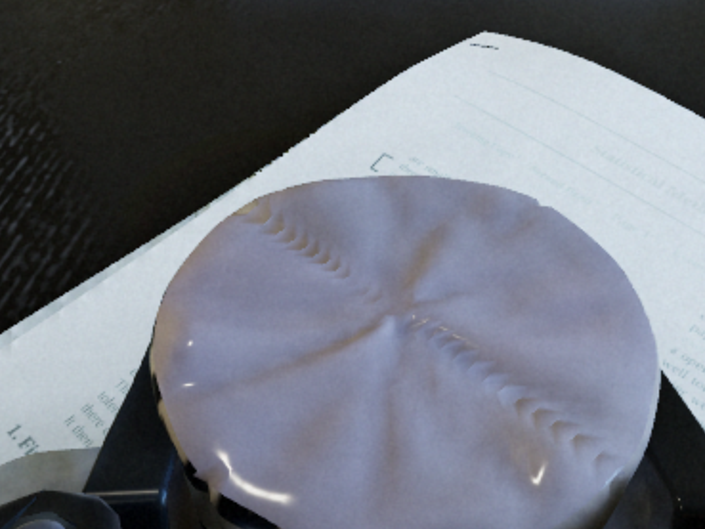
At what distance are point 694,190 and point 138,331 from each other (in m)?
0.143

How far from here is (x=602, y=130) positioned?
217 mm

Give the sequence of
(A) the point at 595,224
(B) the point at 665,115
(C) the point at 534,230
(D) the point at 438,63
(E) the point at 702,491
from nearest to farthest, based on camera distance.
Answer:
(E) the point at 702,491 < (C) the point at 534,230 < (A) the point at 595,224 < (B) the point at 665,115 < (D) the point at 438,63

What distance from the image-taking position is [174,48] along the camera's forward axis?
0.265m

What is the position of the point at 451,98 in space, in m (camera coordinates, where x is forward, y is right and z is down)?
(0.228, 0.029, -0.048)

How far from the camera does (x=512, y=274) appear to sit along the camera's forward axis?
8.2 cm

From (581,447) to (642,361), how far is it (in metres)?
0.012

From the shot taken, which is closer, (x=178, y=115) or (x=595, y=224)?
(x=595, y=224)

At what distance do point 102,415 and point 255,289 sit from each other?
98mm

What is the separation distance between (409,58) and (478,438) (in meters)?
0.208

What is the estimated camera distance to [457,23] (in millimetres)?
273

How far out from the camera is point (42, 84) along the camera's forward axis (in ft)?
0.827

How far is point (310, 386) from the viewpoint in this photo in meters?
0.072

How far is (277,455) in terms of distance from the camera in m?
0.068

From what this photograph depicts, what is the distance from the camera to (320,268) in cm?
8.3

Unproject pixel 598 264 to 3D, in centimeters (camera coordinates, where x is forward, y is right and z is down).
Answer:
(8.3, 2.6, 0.0)

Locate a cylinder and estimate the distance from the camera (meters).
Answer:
(310,426), 0.070 meters

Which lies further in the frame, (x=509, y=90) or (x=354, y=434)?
(x=509, y=90)
